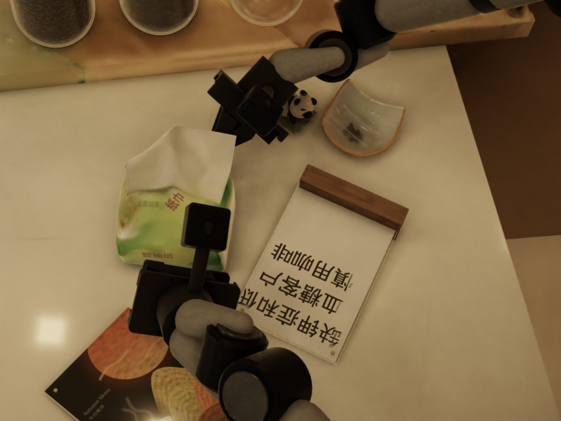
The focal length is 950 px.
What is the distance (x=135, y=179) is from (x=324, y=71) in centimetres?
24.3

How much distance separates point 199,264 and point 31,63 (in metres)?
0.413

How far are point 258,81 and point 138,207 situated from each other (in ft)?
0.639

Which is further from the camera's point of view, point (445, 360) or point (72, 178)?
point (72, 178)

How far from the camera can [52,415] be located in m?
0.986

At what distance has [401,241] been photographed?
1.127 metres

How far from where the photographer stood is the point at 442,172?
1.181 meters

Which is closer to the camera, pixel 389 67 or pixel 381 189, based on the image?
pixel 381 189

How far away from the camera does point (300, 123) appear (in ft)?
3.910

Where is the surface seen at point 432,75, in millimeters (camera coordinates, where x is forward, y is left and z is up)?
(1254, -201, 178)

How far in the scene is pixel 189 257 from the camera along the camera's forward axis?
3.442 feet

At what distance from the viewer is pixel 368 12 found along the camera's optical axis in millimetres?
1053

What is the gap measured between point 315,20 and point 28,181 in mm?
422

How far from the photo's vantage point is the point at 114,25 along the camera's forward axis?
3.953 feet

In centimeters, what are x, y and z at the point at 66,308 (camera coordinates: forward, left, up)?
(104.6, 23.6, -10.8)

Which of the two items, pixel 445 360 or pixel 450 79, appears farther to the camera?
pixel 450 79

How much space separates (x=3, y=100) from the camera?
117.2 cm
